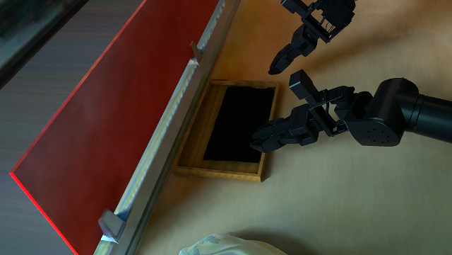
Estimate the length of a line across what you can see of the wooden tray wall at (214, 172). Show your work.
Real span ≈ 22.3 cm
Edges: (175, 169), (256, 177)
Apparent span = √((256 − 175)² + (177 − 169)²) = 81 px
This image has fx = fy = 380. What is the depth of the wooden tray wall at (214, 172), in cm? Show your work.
Distance from the camera = focal length × real span / apparent span = 380 × 22.3 / 81 = 104.6 cm
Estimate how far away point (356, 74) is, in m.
1.239
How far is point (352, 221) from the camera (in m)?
0.865
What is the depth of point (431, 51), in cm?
127.4
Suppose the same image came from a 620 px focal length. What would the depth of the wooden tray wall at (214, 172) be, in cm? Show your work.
Distance from the camera = focal length × real span / apparent span = 620 × 22.3 / 81 = 170.7 cm
